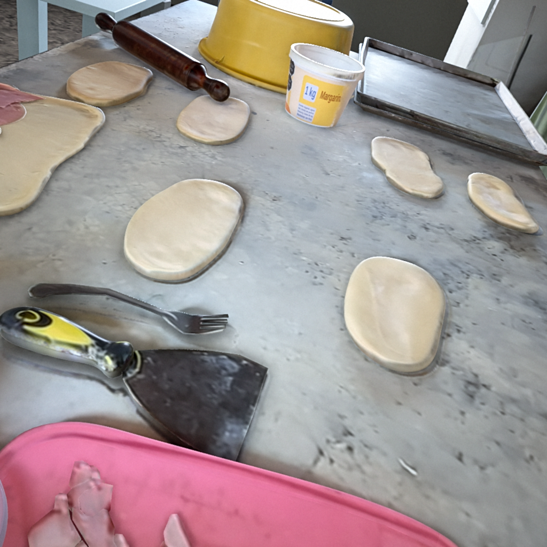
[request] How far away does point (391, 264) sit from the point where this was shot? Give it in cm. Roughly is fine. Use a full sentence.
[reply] The distance between the camera and point (391, 264) comes out to 63 centimetres.
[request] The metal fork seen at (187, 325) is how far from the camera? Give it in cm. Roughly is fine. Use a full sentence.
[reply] Looking through the camera, the metal fork seen at (187, 325) is about 47 centimetres away.
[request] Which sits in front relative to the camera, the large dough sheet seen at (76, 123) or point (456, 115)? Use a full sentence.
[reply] Comparing how far the large dough sheet seen at (76, 123) and point (456, 115) are from the camera, the nearer is the large dough sheet seen at (76, 123).
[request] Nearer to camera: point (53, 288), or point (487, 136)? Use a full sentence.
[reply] In the comparison between point (53, 288) and point (487, 136), the closer to the camera is point (53, 288).
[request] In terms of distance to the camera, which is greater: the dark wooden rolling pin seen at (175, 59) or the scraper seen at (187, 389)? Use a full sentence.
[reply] Of the dark wooden rolling pin seen at (175, 59) and the scraper seen at (187, 389), the more distant from the viewpoint is the dark wooden rolling pin.
